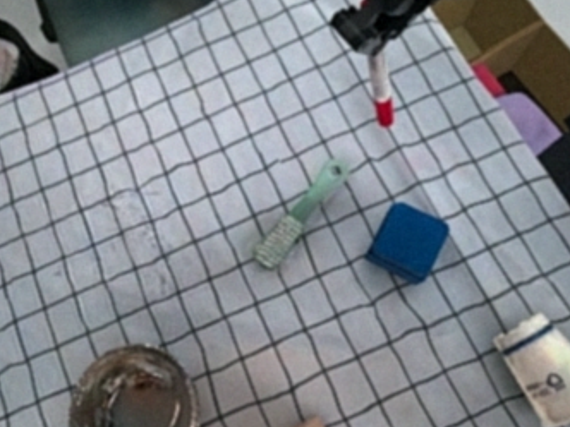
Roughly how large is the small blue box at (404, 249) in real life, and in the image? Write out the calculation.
True size ≈ 7.4 cm
Edges: (393, 273), (423, 212)
Size in pixels = sqrt((423 - 393)^2 + (273 - 212)^2) = 68 px
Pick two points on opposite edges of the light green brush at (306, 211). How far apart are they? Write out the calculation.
True size ≈ 15.7 cm
Edges: (261, 266), (346, 165)
Size in pixels = sqrt((346 - 261)^2 + (266 - 165)^2) = 132 px
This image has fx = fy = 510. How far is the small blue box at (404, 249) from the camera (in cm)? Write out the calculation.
Depth = focal length * true size / size in pixels = 510 * 7.4 / 68 = 55.5 cm
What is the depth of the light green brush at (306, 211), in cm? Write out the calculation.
Depth = focal length * true size / size in pixels = 510 * 15.7 / 132 = 60.7 cm
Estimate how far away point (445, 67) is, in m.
0.631
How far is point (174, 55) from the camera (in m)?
0.682
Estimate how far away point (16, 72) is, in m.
1.184
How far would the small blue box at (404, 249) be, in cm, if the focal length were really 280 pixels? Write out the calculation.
Depth = focal length * true size / size in pixels = 280 * 7.4 / 68 = 30.5 cm
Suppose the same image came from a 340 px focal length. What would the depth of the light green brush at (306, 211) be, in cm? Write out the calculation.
Depth = focal length * true size / size in pixels = 340 * 15.7 / 132 = 40.4 cm
